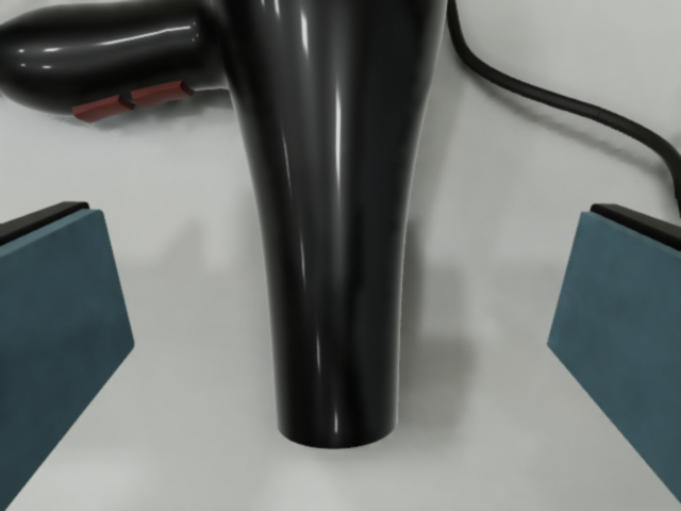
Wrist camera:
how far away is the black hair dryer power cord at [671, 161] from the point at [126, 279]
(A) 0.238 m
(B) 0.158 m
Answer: A
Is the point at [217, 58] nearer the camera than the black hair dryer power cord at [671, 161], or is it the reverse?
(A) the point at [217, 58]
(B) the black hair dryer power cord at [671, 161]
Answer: A
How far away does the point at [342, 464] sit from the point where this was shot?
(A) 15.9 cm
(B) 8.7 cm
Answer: A
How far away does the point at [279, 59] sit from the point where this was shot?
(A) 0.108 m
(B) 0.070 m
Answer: A
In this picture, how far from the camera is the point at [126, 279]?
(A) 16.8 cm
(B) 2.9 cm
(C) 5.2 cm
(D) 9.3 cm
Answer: A
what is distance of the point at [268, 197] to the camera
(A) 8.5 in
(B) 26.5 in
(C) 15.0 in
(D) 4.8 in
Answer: D
